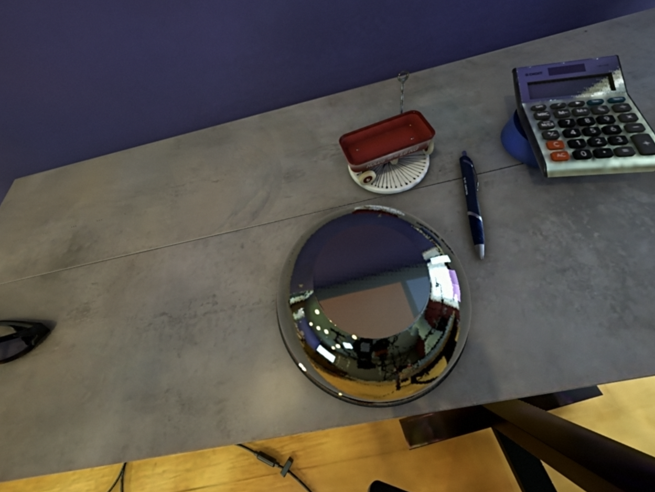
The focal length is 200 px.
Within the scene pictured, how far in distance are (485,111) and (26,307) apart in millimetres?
682

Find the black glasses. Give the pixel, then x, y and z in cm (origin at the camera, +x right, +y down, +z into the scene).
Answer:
(29,337), at (-35.0, 10.8, 24.1)

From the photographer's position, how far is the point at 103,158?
375 mm

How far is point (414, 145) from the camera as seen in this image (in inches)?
8.78

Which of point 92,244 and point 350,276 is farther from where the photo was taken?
point 92,244

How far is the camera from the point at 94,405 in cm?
21.3

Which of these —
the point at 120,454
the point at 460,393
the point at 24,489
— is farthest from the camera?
the point at 24,489

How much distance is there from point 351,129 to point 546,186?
0.252 metres

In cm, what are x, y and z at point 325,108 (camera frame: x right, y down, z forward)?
(-0.3, -22.5, 33.7)

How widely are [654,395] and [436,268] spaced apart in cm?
126.9

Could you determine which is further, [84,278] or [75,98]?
[75,98]

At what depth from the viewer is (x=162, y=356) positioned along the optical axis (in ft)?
0.727

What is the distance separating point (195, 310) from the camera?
23.6 centimetres

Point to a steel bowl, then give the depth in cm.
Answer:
(376, 322), 13.2 cm

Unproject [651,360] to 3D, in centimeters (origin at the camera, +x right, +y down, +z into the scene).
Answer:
(26.3, 9.3, 16.1)

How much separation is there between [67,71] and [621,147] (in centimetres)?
64.8

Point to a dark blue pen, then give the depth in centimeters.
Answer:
(470, 199), 22.7 centimeters

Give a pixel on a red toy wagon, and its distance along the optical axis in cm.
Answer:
(390, 134), 25.1 cm

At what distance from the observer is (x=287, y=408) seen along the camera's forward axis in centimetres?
18.6

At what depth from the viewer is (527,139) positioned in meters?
0.228

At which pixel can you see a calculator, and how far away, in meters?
(575,127), 0.209 meters

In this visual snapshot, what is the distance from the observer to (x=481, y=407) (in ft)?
2.075
